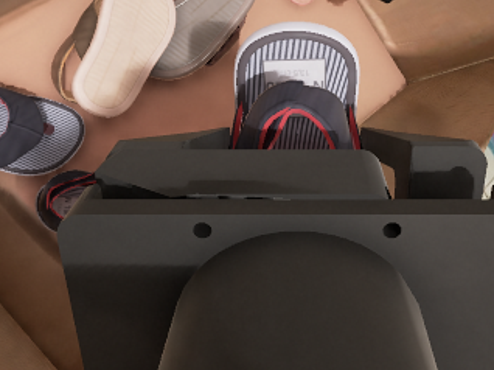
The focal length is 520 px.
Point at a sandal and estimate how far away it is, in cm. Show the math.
Position in the image: (114, 50)
Edges: (79, 17), (155, 63)
Span in the image = √((155 − 79)² + (63 − 17)²) = 89 px
Physical span ≈ 7.3 cm
Depth = focal length × physical span ÷ span in the image = 520 × 7.3 ÷ 89 = 42.7 cm
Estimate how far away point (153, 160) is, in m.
0.13
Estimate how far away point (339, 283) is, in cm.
9.7
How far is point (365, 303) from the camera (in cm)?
9.5
